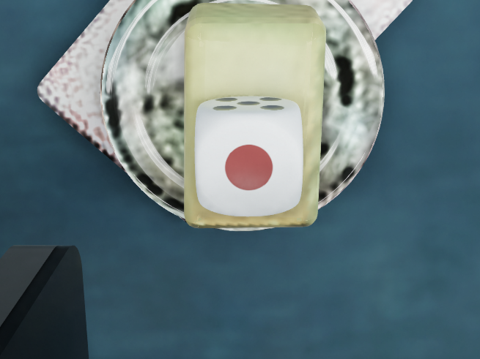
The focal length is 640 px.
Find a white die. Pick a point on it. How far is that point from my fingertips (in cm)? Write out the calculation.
Where the fingertips would meet: pixel (299, 332), depth ≈ 7.5 cm
White die: pixel (239, 178), depth ≈ 10.2 cm
Ahead = object depth − fingertip depth = 10.2 − 7.5 = 2.7 cm
Right of the fingertips ≈ -0.7 cm
Down from the fingertips ≈ -1.7 cm
Distance = √(ahead² + right² + down²) = √(2.7² + (-0.7)² + (-1.7)²) = 3.3 cm
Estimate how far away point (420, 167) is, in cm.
17.5
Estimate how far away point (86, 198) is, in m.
0.18
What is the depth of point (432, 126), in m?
0.17
